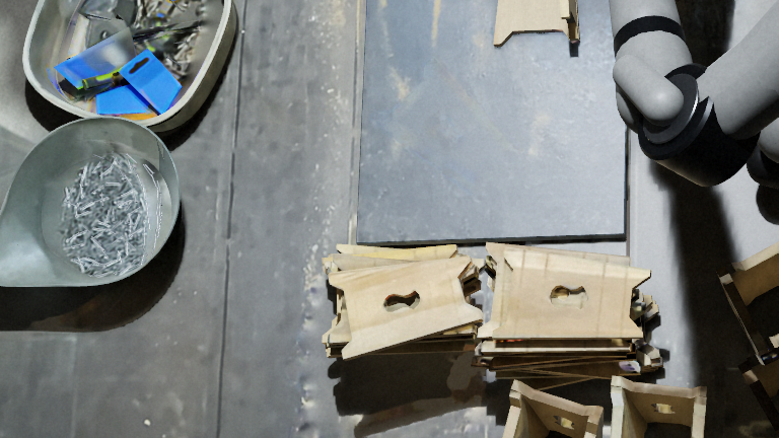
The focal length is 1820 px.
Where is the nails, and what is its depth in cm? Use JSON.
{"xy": [112, 224], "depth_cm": 220.1}
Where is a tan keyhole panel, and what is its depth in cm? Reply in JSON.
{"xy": [621, 280], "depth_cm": 190.2}
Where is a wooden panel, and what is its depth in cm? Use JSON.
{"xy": [585, 361], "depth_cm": 195.3}
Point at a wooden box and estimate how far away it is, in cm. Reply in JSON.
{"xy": [737, 282], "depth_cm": 191.9}
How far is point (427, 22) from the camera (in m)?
2.18
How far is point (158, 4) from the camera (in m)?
2.28
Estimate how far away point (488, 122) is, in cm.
213.3
